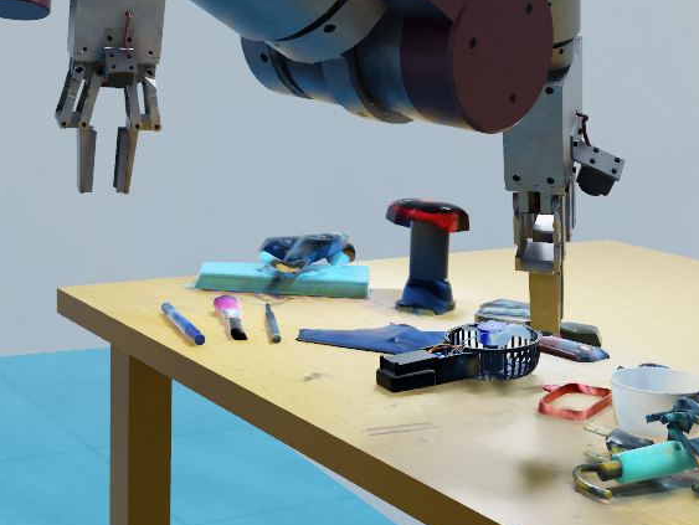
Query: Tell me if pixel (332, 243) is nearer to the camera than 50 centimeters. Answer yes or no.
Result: no
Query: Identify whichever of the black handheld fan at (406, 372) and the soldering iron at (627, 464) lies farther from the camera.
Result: the black handheld fan
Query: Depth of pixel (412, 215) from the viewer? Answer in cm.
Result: 127.5 centimeters
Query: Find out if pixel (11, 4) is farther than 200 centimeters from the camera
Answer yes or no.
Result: no
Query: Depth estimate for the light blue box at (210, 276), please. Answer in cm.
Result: 134.0 centimeters
